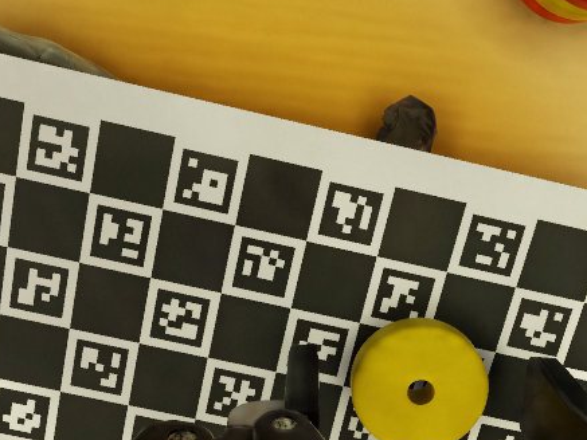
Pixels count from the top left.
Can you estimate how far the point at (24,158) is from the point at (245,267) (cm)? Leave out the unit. 6.5
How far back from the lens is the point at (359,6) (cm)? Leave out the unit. 18.1
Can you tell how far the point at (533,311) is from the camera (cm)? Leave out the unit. 17.3
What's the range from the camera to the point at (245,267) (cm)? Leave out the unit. 17.3
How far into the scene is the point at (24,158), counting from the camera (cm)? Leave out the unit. 16.8
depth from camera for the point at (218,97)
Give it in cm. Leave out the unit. 18.5
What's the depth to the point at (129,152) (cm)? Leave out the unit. 16.7
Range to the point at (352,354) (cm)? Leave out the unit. 17.7
